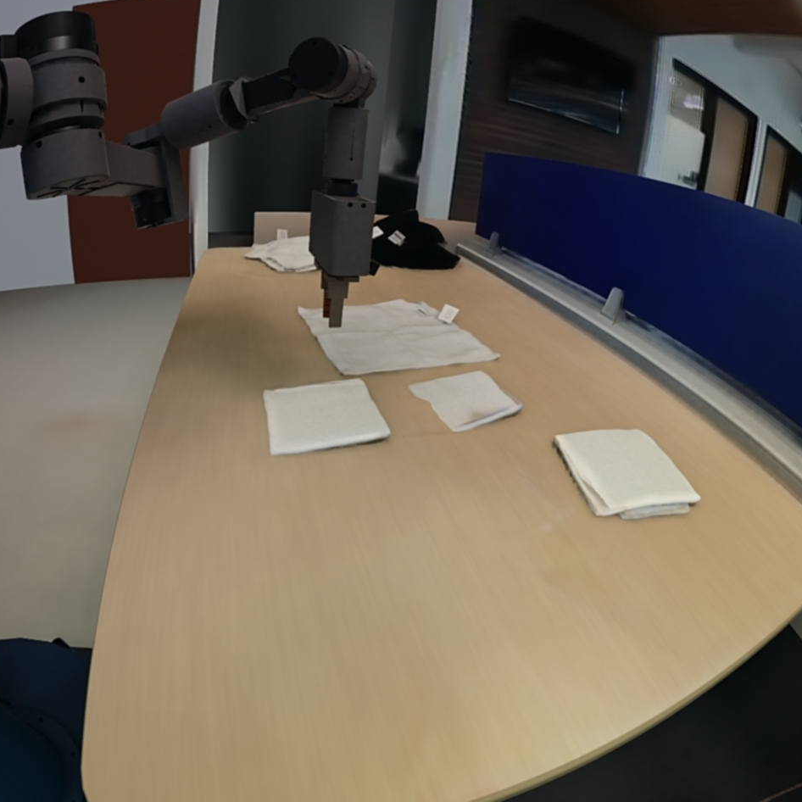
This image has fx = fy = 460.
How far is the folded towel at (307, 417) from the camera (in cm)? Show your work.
Real span ≈ 14.2 cm
Edge pixels: (267, 423), (378, 409)
Span in pixels = √((378 − 267)² + (423 − 409)²) = 112 px
Depth = focal length × real span ÷ span in pixels = 460 × 14.2 ÷ 112 = 58.3 cm
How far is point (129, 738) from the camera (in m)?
0.220
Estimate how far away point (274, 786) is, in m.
0.211
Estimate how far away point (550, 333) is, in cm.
96.4
